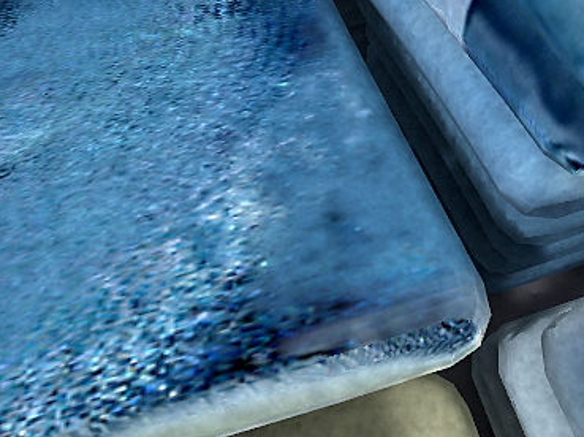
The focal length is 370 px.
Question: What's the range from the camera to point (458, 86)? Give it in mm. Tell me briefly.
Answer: I'd say 122 millimetres.

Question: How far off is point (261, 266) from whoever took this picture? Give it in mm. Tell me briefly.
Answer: Somewhere near 91 millimetres.

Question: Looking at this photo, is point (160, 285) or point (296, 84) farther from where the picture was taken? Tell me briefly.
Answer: I think point (296, 84).

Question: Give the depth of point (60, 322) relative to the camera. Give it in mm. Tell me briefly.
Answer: The depth is 97 millimetres.

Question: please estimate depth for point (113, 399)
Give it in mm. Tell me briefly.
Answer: Estimated at 85 millimetres.

